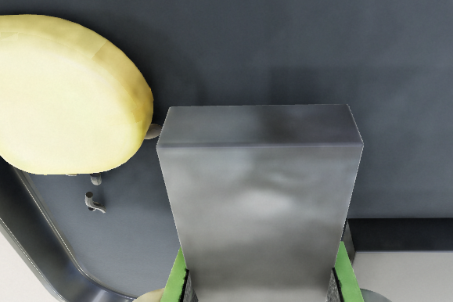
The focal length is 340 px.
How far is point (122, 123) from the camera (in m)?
0.121
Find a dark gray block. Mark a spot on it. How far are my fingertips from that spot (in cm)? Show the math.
Where the fingertips would meet: at (261, 256), depth: about 15.8 cm
Dark gray block: at (278, 241), depth: about 12.1 cm
Forward = object depth - fingertip depth = 12.1 - 15.8 = -3.7 cm
Right of the fingertips: about 0.6 cm
Down from the fingertips: about -1.8 cm
Straight-line distance = sqrt(forward^2 + right^2 + down^2) = sqrt((-3.7)^2 + 0.6^2 + (-1.8)^2) = 4.2 cm
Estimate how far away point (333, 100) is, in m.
0.137
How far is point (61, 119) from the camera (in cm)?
12.0
